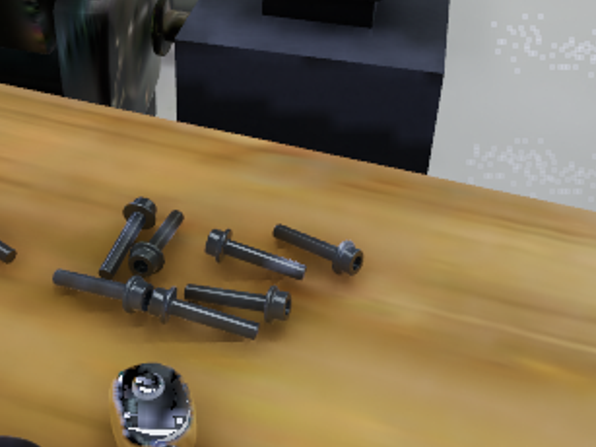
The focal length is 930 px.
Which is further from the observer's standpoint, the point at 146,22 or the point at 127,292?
the point at 146,22

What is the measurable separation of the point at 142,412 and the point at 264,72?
0.259m

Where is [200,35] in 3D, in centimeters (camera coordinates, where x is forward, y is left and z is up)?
(48.2, 5.1, 9.8)

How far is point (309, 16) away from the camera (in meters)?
0.501

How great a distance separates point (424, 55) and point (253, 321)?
224 mm

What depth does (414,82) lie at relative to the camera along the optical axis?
46.9 centimetres

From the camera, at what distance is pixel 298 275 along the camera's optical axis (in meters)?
0.328

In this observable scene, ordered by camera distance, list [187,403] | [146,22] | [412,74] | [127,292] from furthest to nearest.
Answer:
[146,22]
[412,74]
[127,292]
[187,403]

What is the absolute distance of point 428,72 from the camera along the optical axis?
465mm

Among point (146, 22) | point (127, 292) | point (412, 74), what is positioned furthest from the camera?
point (146, 22)

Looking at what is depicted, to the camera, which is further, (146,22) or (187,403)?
(146,22)

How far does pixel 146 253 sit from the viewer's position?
1.051 ft

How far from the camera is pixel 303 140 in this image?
1.647 feet

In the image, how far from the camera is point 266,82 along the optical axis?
19.04 inches

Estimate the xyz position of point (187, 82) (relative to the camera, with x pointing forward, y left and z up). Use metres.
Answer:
(0.492, 0.059, 0.075)

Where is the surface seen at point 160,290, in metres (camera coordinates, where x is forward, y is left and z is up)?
(0.306, 0.045, -0.022)

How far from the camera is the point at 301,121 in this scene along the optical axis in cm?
49.5

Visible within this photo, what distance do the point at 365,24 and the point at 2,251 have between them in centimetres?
25.1

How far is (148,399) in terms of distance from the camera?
26.2 centimetres

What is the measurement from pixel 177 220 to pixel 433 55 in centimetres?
19.6

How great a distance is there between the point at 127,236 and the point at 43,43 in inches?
20.43

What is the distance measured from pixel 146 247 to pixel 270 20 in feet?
0.714

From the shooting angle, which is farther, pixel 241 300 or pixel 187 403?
pixel 241 300
